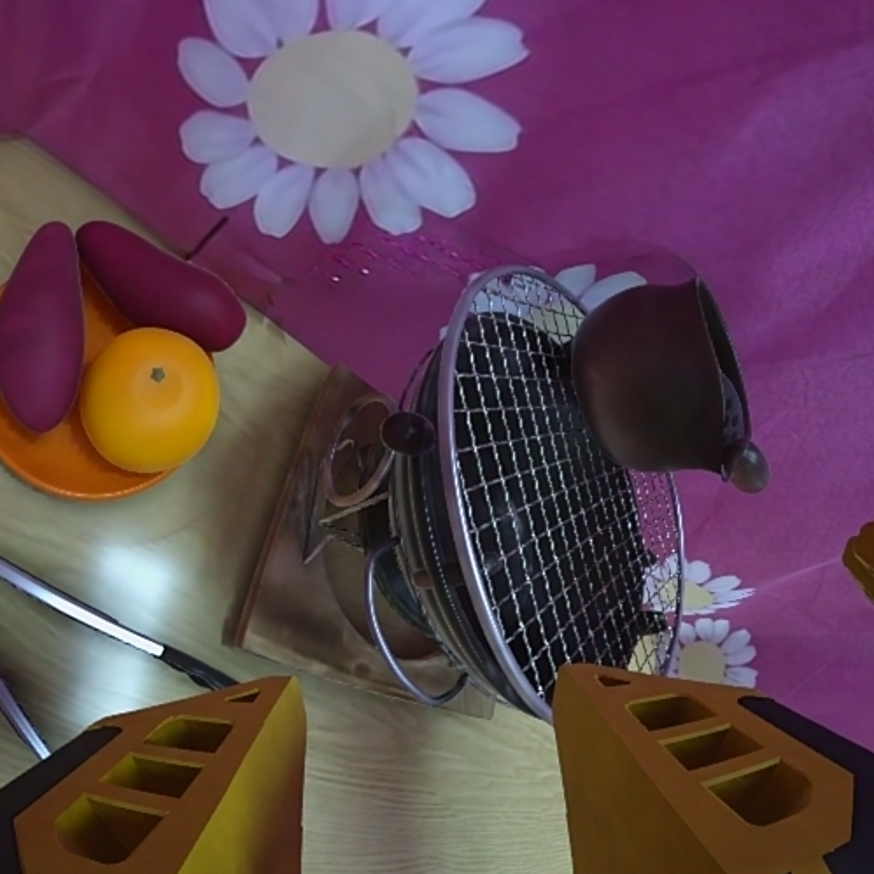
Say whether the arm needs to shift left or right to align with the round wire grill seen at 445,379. right
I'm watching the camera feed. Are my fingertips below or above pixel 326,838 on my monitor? above
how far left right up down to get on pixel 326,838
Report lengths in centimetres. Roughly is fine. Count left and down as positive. (6, 25)
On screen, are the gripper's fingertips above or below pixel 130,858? above
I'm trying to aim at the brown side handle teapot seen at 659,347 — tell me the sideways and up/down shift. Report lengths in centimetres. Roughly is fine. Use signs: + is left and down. (-12, -5)
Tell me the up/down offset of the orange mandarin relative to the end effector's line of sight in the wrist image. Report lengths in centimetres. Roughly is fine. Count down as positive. -3
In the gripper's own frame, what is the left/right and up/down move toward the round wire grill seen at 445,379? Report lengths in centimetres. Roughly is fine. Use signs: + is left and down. (-1, -4)
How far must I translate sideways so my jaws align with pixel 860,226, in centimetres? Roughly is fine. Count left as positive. -24
